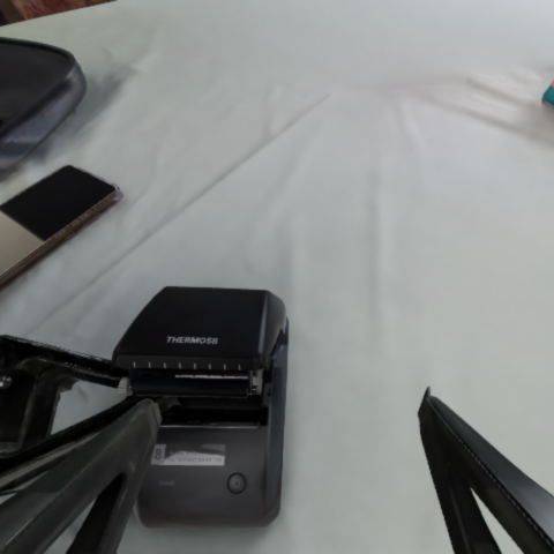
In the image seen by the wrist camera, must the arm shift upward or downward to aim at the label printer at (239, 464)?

down

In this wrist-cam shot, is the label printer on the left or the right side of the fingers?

left

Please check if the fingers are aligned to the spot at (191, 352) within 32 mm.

No.

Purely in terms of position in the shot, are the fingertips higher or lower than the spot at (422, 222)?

Lower.

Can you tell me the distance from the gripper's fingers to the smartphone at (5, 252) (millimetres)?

315

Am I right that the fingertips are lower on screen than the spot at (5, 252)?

Yes.

